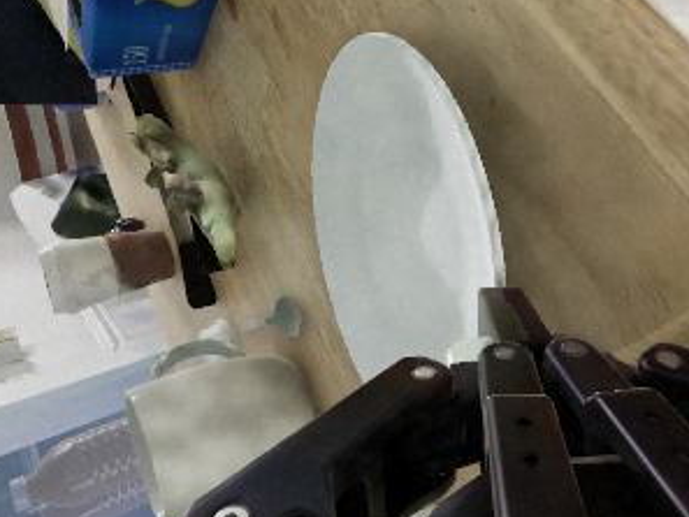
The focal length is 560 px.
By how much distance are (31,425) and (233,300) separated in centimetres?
81.4

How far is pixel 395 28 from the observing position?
9.04 inches

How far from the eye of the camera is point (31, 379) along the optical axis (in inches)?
46.71

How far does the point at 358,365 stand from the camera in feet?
0.96

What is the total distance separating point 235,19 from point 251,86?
0.151ft

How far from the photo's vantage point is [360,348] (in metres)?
0.29

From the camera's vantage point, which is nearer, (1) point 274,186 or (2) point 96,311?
(1) point 274,186

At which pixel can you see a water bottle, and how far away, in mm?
(82, 462), 563 mm

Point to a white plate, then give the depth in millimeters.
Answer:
(393, 272), 263 millimeters

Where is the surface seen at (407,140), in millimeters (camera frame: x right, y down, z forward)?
(26, -49, 224)

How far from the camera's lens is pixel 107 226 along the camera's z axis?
1.40 m

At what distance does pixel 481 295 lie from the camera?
0.16 m

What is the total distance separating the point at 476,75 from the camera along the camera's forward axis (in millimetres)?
197

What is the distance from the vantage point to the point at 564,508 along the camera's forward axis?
0.241 ft

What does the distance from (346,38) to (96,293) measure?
501mm

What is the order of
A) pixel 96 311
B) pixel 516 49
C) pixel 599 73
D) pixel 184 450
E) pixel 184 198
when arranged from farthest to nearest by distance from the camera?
1. pixel 96 311
2. pixel 184 198
3. pixel 184 450
4. pixel 516 49
5. pixel 599 73

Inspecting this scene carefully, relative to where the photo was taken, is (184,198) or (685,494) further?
(184,198)

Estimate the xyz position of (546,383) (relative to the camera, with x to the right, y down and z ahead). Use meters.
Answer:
(0.045, 0.027, 0.121)

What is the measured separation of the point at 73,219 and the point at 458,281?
1.34 metres
